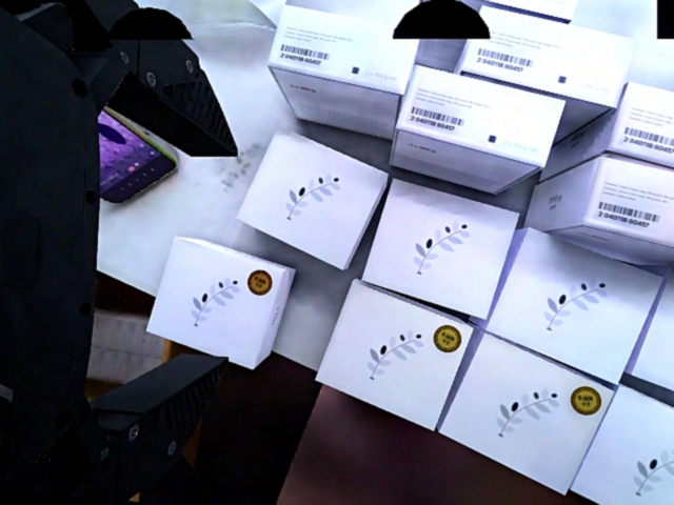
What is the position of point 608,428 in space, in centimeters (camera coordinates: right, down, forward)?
(20.3, 13.2, 24.5)

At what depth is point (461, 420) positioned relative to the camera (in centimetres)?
25.7

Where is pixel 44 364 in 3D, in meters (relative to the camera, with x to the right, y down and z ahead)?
(-0.056, 0.021, 0.063)

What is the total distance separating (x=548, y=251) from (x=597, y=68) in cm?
12.6

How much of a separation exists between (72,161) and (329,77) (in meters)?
0.204

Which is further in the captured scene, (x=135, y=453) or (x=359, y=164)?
(x=359, y=164)

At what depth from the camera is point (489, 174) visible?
0.845 feet

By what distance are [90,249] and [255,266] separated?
207mm

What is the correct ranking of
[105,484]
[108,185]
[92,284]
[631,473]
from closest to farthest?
[92,284] < [105,484] < [631,473] < [108,185]

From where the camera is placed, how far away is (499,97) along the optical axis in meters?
0.220

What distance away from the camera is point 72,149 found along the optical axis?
6.7cm

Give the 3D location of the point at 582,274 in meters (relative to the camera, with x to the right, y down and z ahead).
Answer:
(0.187, 0.016, 0.250)

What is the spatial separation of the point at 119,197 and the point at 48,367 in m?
0.325

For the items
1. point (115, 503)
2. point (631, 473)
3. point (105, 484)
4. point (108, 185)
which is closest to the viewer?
point (115, 503)

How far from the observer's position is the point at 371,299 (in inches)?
10.50

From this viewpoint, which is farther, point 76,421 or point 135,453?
point 135,453

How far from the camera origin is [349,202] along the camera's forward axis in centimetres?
27.0

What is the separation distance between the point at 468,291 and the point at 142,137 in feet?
1.007

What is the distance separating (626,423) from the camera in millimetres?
244

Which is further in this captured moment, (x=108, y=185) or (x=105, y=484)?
(x=108, y=185)

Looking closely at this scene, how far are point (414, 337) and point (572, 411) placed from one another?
12.9 centimetres

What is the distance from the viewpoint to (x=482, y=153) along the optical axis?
0.732ft

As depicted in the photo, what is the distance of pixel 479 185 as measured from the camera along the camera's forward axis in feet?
0.959
